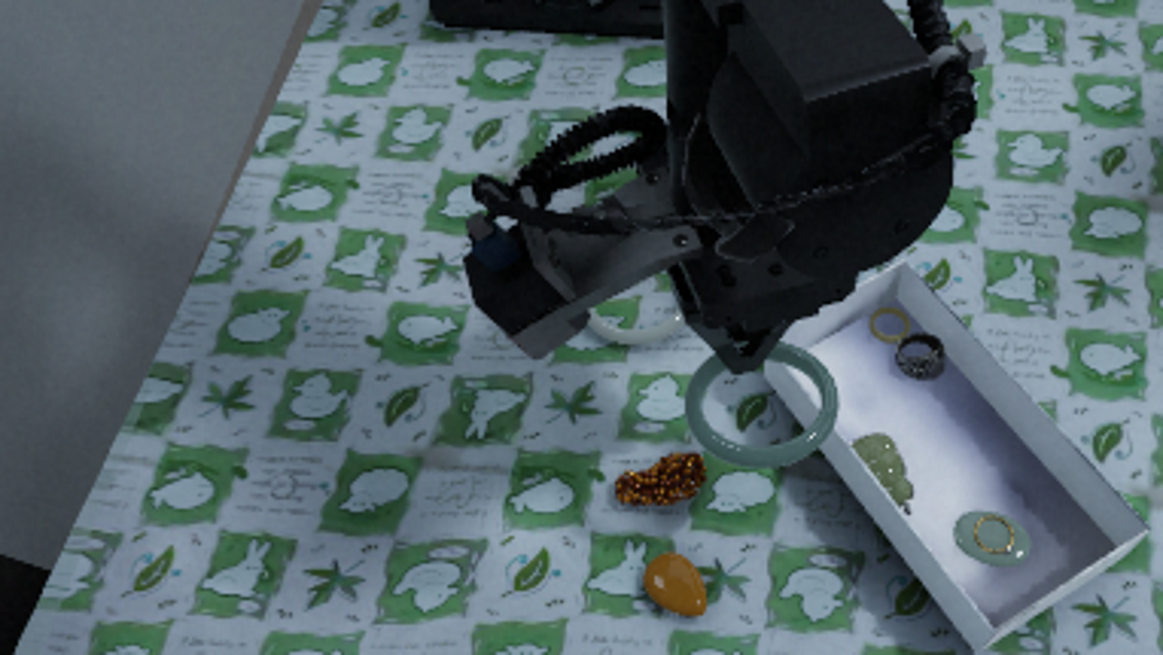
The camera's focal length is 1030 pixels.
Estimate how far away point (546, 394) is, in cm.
58.9
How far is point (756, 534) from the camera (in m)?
0.544
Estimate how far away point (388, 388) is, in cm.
59.5
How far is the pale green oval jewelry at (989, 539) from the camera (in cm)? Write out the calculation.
Real span ≈ 3.8 cm
Edge pixels: (952, 539), (1029, 539)
Span in the image = 1029 − 952 = 77 px
Depth = focal length × real span ÷ span in the image = 1030 × 3.8 ÷ 77 = 50.8 cm
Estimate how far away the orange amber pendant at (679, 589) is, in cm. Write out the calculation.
Real span ≈ 3.7 cm
Edge pixels: (651, 561), (703, 612)
Span in the image = √((703 − 651)² + (612 − 561)²) = 73 px
Depth = focal length × real span ÷ span in the image = 1030 × 3.7 ÷ 73 = 52.2 cm
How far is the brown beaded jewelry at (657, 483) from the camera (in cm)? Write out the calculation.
Real span ≈ 5.0 cm
Edge pixels: (618, 498), (706, 467)
Span in the image = √((706 − 618)² + (498 − 467)²) = 93 px
Depth = focal length × real span ÷ span in the image = 1030 × 5.0 ÷ 93 = 55.4 cm
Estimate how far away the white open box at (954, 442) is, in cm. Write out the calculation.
Real span ≈ 10.1 cm
Edge pixels: (868, 509), (1024, 390)
Span in the image = √((1024 − 868)² + (509 − 390)²) = 196 px
Depth = focal length × real span ÷ span in the image = 1030 × 10.1 ÷ 196 = 53.1 cm
